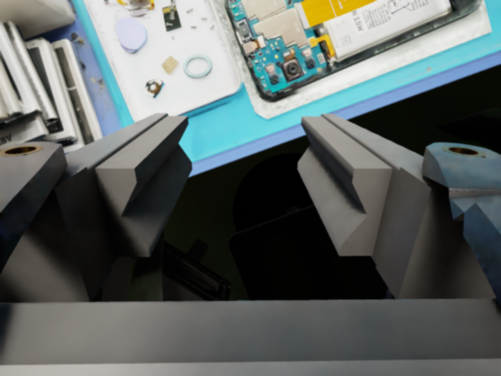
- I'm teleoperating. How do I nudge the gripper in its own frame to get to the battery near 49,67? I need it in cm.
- Left: 12.1 centimeters, up: 2.5 centimeters, forward: 8.3 centimeters
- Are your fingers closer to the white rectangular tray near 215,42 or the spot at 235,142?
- The spot at 235,142
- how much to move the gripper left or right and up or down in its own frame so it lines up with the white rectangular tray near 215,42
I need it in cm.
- Left: 2.0 centimeters, up: 4.1 centimeters
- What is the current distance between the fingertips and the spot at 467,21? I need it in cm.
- 19.3 centimeters
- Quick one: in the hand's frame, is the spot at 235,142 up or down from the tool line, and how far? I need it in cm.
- Down: 2.4 centimeters
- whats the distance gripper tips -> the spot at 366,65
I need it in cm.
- 13.2 centimeters
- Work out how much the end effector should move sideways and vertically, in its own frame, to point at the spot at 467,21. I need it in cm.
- Right: 15.1 centimeters, up: 5.3 centimeters
